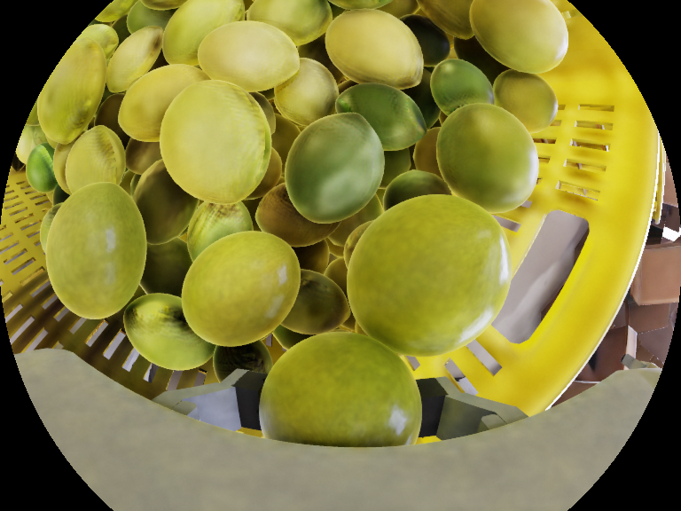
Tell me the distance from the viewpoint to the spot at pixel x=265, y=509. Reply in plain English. Roughly 1.6cm from the viewpoint.
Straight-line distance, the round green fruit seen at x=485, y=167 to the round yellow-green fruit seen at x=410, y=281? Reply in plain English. I'd say 6.4cm.
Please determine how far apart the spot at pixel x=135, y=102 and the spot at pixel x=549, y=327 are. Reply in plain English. ~21.4cm
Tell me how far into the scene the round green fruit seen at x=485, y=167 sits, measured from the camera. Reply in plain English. Depth: 8.0cm.
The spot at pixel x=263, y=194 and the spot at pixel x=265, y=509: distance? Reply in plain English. roughly 13.7cm
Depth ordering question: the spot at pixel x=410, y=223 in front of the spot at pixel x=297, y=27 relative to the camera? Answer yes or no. Yes
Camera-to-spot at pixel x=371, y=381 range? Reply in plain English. Roughly 5.0cm.
